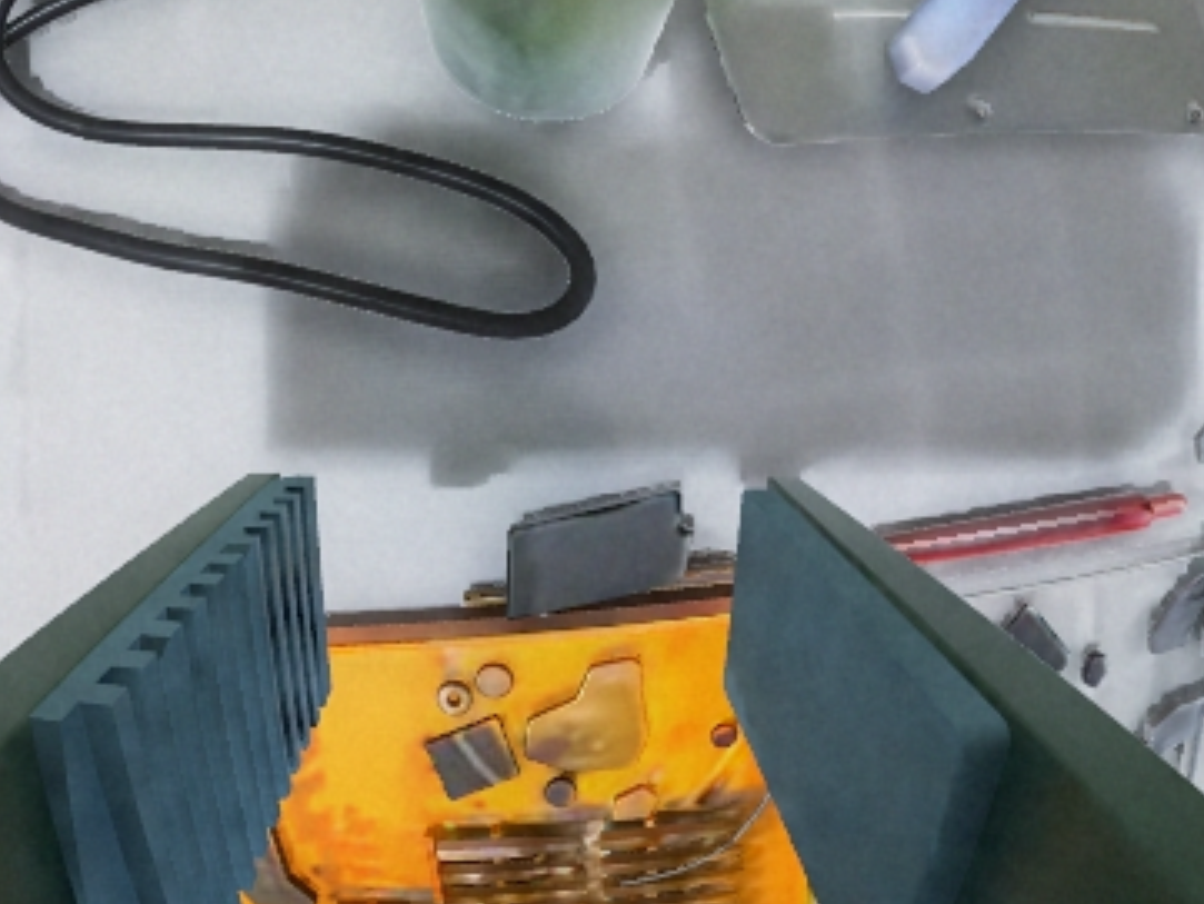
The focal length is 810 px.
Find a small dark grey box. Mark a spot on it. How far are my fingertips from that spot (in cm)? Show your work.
Where the fingertips would meet: pixel (523, 593), depth ≈ 8.1 cm
Small dark grey box: pixel (581, 548), depth ≈ 12.9 cm
Ahead = object depth - fingertip depth = 12.9 - 8.1 = 4.8 cm
Right of the fingertips ≈ 0.8 cm
Down from the fingertips ≈ 0.1 cm
Straight-line distance = √(ahead² + right² + down²) = √(4.8² + 0.8² + 0.1²) = 4.9 cm
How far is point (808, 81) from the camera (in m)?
0.126
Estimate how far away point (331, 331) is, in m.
0.131
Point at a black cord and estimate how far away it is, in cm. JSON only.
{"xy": [98, 238], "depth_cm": 11.7}
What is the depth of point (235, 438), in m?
0.132
